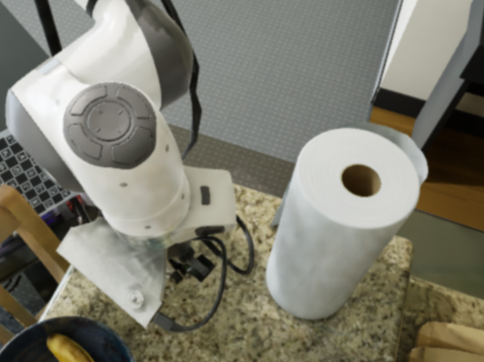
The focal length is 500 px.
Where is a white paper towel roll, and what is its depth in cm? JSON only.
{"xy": [339, 228], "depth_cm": 49.4}
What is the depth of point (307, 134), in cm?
215.4
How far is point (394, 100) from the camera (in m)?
2.190
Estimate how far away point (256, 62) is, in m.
2.357
